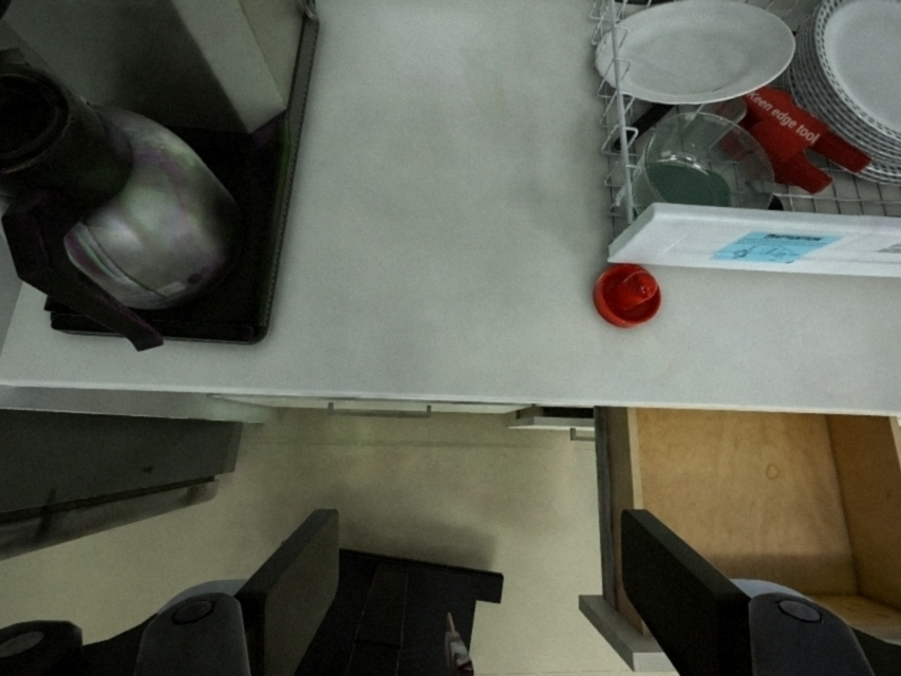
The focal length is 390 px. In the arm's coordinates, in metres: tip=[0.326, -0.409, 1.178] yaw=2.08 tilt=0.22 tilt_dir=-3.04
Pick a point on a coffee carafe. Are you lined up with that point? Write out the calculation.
Coffee carafe: at (53, 175)
Going straight down, the gripper lands at: (430, 440)
Gap right in the image ≈ -0.273 m
Gap up in the image ≈ 0.200 m
Image right, in the arm's axes = (cos(yaw), sin(yaw)) = (cos(2.08), sin(2.08)) = (-0.487, 0.873)
Image up, in the arm's axes = (-sin(yaw), cos(yaw)) = (-0.873, -0.487)
Move = gap right × image right + gap up × image up = -0.273 × (-0.487, 0.873) + 0.200 × (-0.873, -0.487) = (-0.042, -0.336) m
Target = tip + move = (0.326, -0.409) + (-0.042, -0.336) = (0.284, -0.745) m
Distance to move = √((-0.042)² + (-0.336)²) = 0.339 m
Lined up (within 0.02 m)? 0.339 ≥ 0.02, so no
